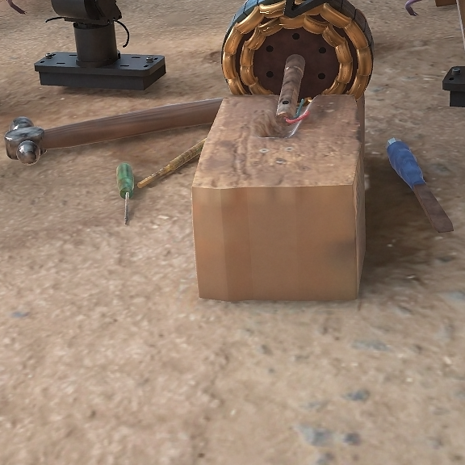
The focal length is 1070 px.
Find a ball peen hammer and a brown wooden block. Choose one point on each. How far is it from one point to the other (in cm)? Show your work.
Ball peen hammer: pixel (18, 145), depth ≈ 142.6 cm
Brown wooden block: pixel (264, 232), depth ≈ 100.4 cm
Gap in the image plane ≈ 28.1 cm
Depth gap = 142.6 − 100.4 = 42.2 cm
Total distance = √(gap in the image plane² + depth gap²) = √(28.1² + 42.2²) = 50.7 cm
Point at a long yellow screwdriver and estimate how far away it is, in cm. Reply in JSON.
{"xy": [198, 148], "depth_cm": 137.8}
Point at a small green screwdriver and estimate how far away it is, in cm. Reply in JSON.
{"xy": [122, 169], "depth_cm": 132.7}
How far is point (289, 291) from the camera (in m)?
1.025
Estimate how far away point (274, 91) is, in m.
1.219
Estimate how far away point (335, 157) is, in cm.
102.5
